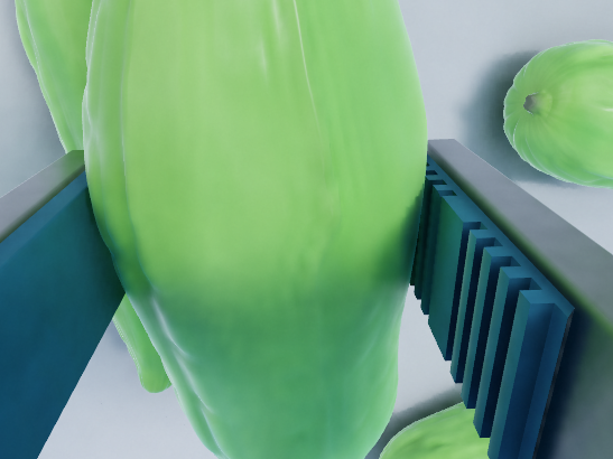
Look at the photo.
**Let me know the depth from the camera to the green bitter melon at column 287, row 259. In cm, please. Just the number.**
5.3

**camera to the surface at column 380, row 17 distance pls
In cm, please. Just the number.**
5.0

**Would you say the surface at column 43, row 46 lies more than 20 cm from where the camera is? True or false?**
false

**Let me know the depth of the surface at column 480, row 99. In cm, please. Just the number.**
18.3

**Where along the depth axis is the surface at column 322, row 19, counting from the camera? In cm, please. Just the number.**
4.4

